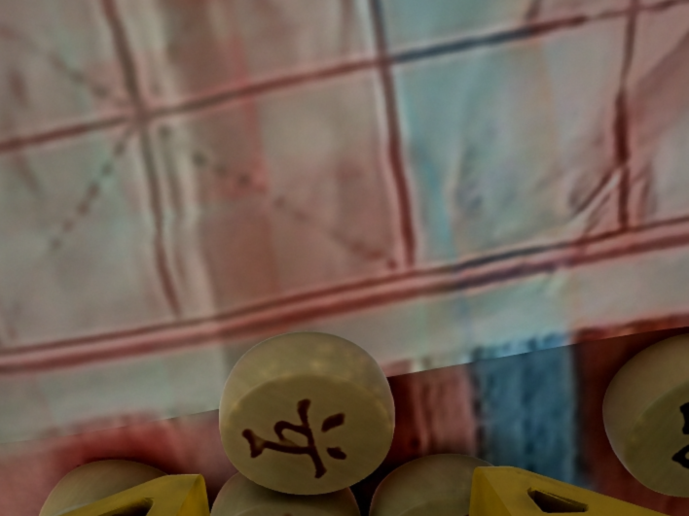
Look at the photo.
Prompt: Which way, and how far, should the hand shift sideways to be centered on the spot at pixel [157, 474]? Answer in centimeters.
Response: Left by 3 centimeters

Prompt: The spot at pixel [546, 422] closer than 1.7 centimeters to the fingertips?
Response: No

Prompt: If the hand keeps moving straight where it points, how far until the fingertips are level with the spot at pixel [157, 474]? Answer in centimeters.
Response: 2 centimeters

